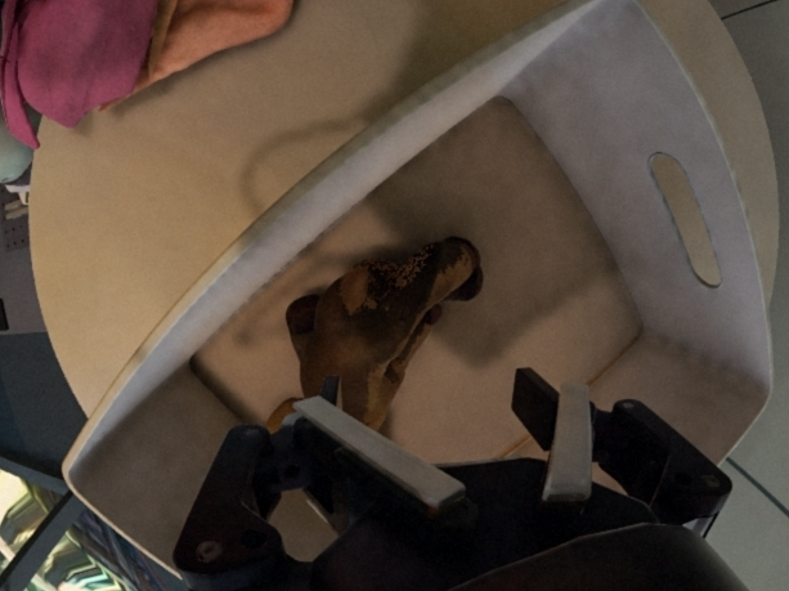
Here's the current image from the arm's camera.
> How far would the fingers have to move in a straight line to touch the surface at column 627, row 99?
18.9 centimetres
> Is the surface at column 147, row 17 within a radius of 13 centimetres around the gripper fingertips? Yes or no?
no
> I need to point straight at the surface at column 394, row 39. How much left/right, how much up/down?
0.4 centimetres to the left and 22.0 centimetres up
